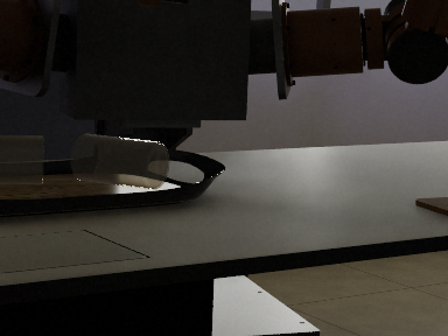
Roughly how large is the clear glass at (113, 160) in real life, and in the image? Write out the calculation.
Real size ≈ 13.3 cm
Opposite edges: (71, 156), (168, 167)
Size in the image = √((168 − 71)² + (167 − 156)²) = 98 px
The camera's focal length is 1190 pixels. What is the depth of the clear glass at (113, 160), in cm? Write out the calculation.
Distance = focal length × real size / size in the image = 1190 × 13.3 / 98 = 161.5 cm
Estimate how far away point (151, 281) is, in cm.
118.0
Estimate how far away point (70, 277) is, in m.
1.130
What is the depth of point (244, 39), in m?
2.297
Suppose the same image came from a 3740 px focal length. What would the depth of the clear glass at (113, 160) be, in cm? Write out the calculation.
Distance = focal length × real size / size in the image = 3740 × 13.3 / 98 = 507.6 cm
